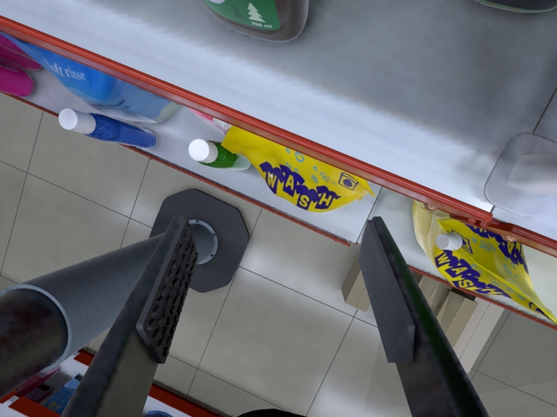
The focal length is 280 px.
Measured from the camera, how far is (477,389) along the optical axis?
123.8cm

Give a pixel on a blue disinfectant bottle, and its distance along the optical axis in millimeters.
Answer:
[126, 132], 462 millimeters

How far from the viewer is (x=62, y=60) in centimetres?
36.7

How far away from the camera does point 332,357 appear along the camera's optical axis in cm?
130.8

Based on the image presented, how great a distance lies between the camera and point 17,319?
453 millimetres

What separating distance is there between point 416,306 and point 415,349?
1.2 centimetres

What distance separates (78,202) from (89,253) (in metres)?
0.262

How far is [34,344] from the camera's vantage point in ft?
1.505

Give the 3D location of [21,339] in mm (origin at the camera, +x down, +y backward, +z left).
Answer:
(211, -441, 412)

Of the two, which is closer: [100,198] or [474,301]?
[474,301]

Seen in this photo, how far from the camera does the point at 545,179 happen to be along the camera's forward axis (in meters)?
0.148

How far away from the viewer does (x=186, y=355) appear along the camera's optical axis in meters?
1.402

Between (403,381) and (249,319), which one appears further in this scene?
(249,319)

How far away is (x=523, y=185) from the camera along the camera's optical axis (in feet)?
0.541

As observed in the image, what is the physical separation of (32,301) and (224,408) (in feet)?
4.151

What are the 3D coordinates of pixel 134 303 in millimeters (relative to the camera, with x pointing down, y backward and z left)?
(29, -84, 44)

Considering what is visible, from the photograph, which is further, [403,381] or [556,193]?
[556,193]

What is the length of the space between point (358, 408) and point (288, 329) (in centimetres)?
51.0
